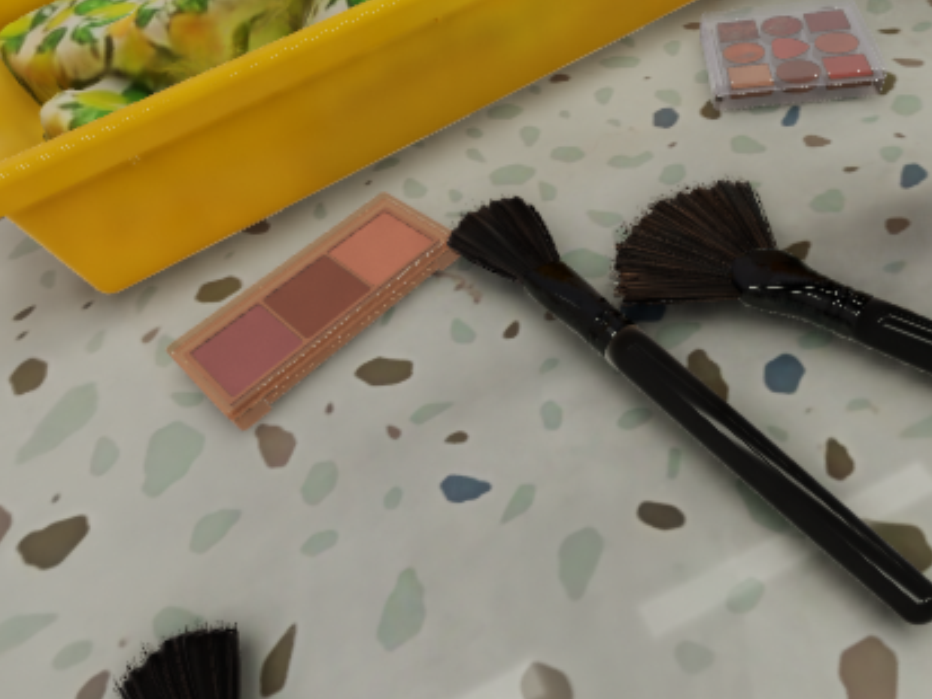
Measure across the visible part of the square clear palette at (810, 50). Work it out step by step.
Physical size ≈ 7.2 cm
Opposite edges: (706, 60), (875, 44)
Size in pixels = sqrt((875 - 706)^2 + (60 - 44)^2) = 170 px
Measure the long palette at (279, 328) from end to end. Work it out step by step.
Physical size ≈ 10.3 cm
Opposite edges: (203, 391), (421, 213)
Size in pixels = sqrt((421 - 203)^2 + (391 - 213)^2) = 281 px
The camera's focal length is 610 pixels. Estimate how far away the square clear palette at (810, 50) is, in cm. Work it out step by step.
Depth = focal length * physical size / size in pixels = 610 * 7.2 / 170 = 25.8 cm
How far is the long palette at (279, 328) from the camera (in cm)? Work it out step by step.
Depth = focal length * physical size / size in pixels = 610 * 10.3 / 281 = 22.4 cm
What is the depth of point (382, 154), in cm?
28.2
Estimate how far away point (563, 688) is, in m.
0.148
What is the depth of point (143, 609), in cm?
17.4
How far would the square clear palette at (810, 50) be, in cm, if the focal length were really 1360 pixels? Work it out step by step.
Depth = focal length * physical size / size in pixels = 1360 * 7.2 / 170 = 57.6 cm
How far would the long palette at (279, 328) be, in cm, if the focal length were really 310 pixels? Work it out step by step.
Depth = focal length * physical size / size in pixels = 310 * 10.3 / 281 = 11.4 cm
